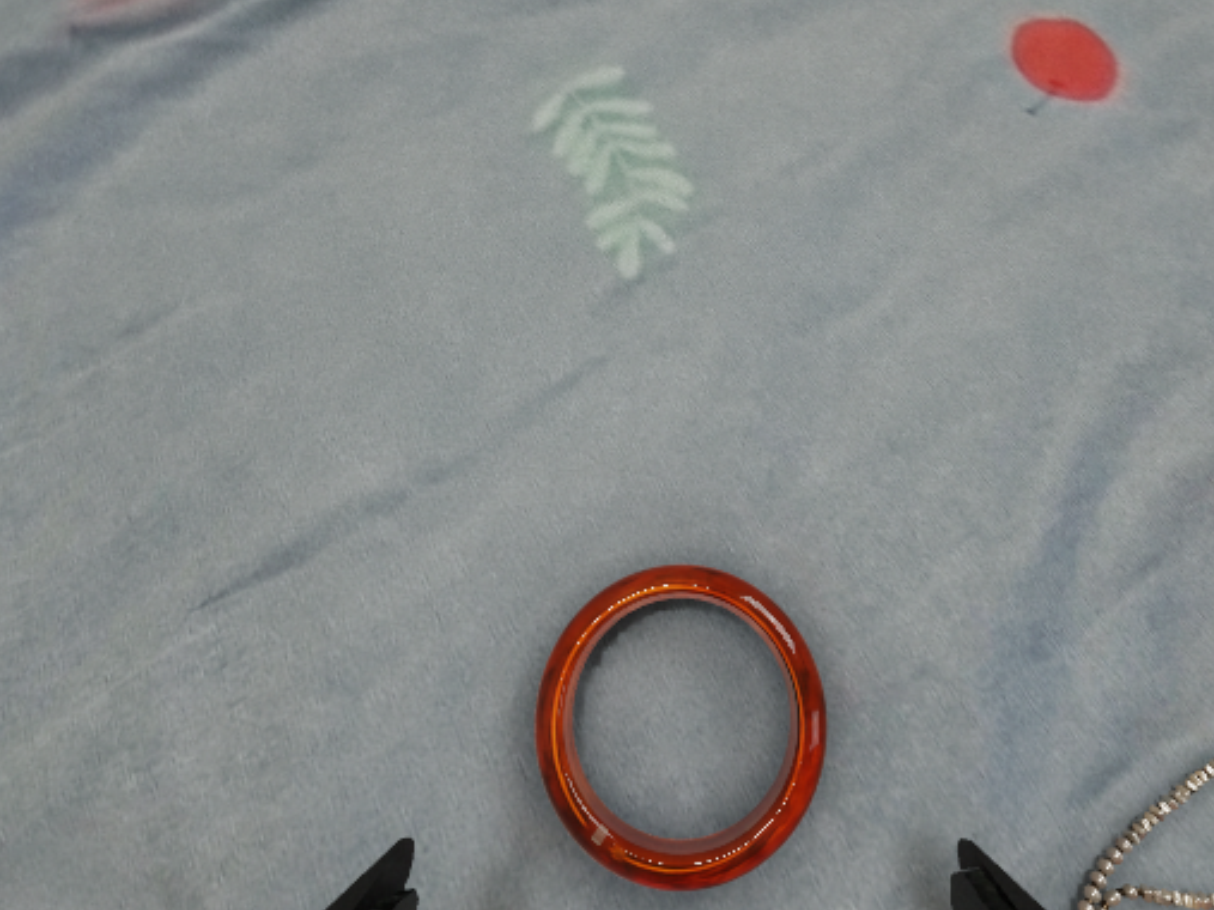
> Tell me if the reddish-brown bangle would slide into a 4.5 inches opening without touching the sides.
1: Yes
2: No
1
> Tell me the distance from the viewpoint to the reddish-brown bangle.
1: 5.4 inches
2: 2.6 inches
1
